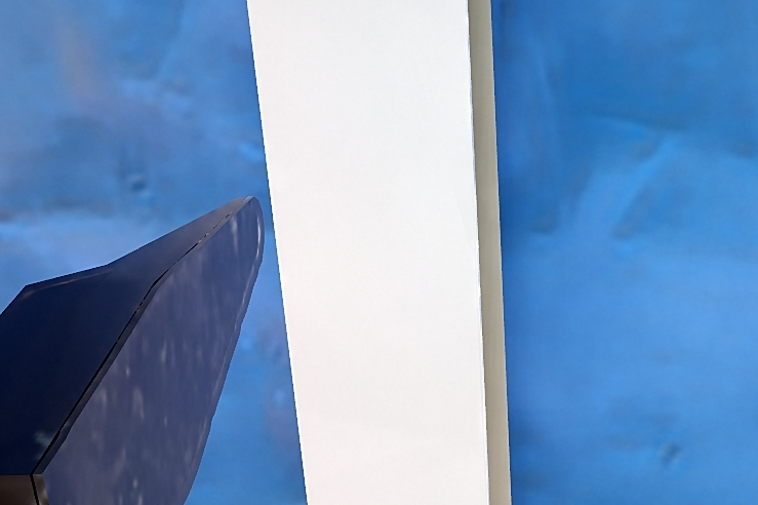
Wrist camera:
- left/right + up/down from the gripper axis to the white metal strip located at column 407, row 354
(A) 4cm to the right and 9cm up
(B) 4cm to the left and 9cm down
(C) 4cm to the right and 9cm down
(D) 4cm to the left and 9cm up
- B
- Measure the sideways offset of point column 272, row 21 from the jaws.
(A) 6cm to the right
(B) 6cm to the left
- B
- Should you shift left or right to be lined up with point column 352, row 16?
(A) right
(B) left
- B
